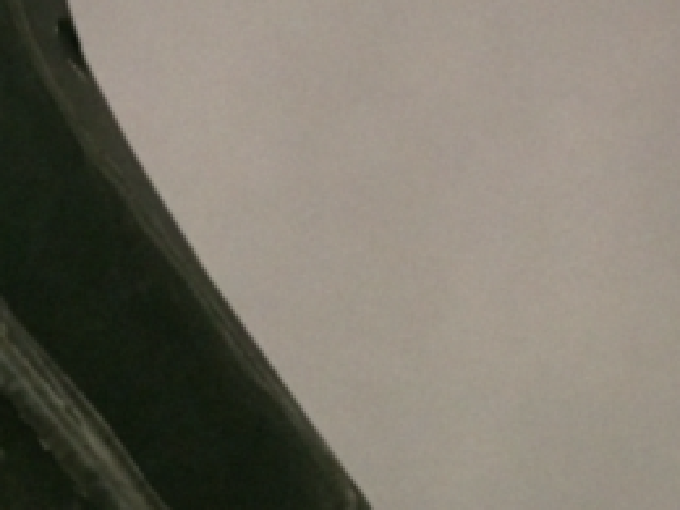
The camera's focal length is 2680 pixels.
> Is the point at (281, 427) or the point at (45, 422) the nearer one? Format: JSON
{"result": "point at (45, 422)"}
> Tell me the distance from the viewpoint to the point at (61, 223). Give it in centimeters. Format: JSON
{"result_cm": 35.5}
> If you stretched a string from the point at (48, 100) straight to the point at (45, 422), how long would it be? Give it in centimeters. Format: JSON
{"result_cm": 7.5}
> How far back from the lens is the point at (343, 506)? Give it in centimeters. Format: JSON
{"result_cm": 34.4}
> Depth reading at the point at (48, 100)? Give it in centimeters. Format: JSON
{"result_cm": 35.4}
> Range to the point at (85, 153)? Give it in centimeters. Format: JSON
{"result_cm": 35.3}
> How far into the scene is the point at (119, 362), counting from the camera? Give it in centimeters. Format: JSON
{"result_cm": 35.3}
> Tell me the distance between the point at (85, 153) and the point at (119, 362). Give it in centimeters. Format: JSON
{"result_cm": 2.8}
